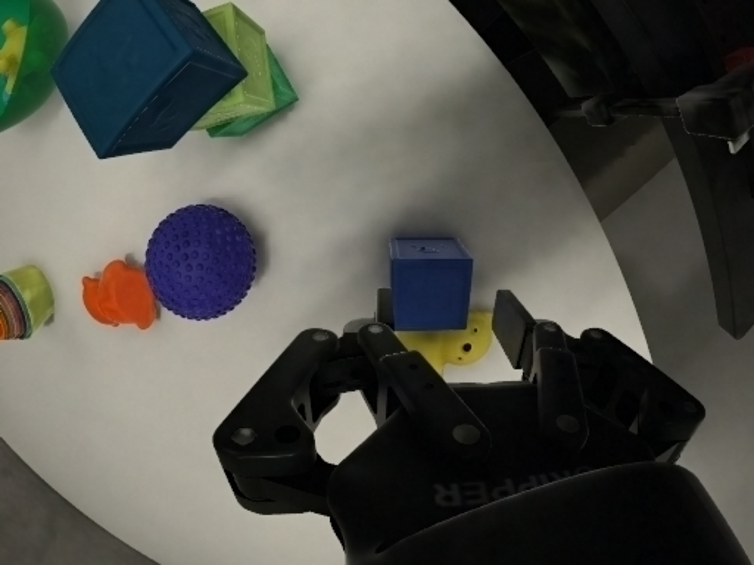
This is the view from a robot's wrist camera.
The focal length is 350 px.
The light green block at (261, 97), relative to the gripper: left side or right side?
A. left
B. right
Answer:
A. left
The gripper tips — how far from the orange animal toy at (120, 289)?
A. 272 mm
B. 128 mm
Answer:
A. 272 mm
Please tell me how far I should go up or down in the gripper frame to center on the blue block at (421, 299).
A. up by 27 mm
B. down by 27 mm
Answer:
B. down by 27 mm
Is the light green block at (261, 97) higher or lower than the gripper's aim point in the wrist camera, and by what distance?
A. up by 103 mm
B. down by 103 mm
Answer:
A. up by 103 mm
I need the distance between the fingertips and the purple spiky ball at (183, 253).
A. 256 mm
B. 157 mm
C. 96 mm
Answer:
B. 157 mm
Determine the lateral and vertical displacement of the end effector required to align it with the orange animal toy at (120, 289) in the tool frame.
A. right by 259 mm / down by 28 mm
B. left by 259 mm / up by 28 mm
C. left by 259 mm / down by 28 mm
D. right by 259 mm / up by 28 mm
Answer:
C. left by 259 mm / down by 28 mm
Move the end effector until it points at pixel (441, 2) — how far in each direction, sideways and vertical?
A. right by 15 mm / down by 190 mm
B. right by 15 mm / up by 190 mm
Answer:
B. right by 15 mm / up by 190 mm
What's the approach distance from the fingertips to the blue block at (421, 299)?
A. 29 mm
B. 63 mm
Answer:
B. 63 mm
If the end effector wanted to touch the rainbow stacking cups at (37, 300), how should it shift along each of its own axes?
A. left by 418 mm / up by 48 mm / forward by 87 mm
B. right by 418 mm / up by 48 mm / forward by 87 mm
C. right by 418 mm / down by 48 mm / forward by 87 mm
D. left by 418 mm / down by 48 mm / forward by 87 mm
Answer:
D. left by 418 mm / down by 48 mm / forward by 87 mm
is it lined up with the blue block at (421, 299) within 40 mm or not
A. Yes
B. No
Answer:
A. Yes
